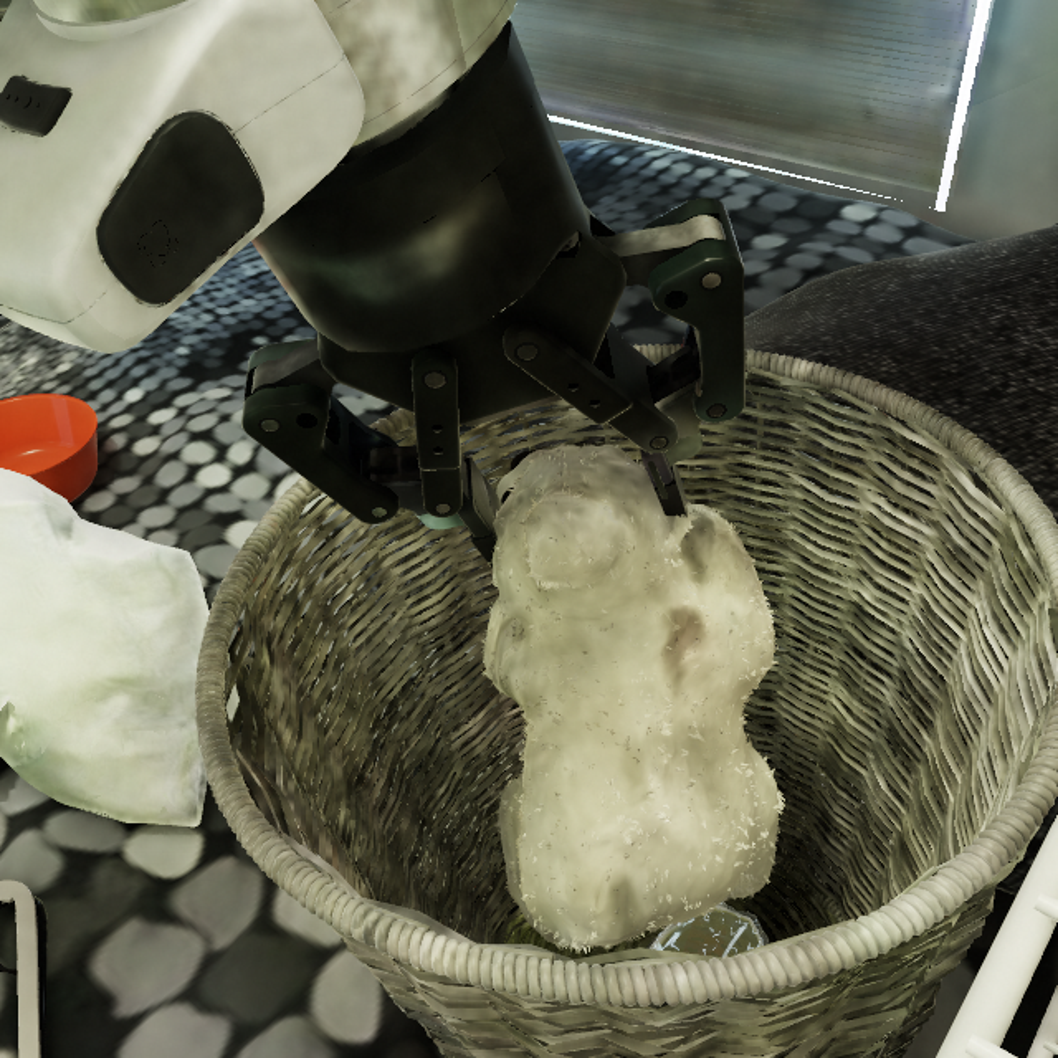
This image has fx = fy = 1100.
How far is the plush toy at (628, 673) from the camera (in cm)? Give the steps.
Physical span ~ 15.5 cm
Edges: (615, 446), (645, 933)
Span in the image = sqrt((645 - 615)**2 + (933 - 446)**2) = 488 px
Distance from the camera = focal length * physical span / span in the image = 1100 * 15.5 / 488 = 34.9 cm
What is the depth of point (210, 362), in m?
0.992
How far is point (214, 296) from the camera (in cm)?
108.8
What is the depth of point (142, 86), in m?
0.177
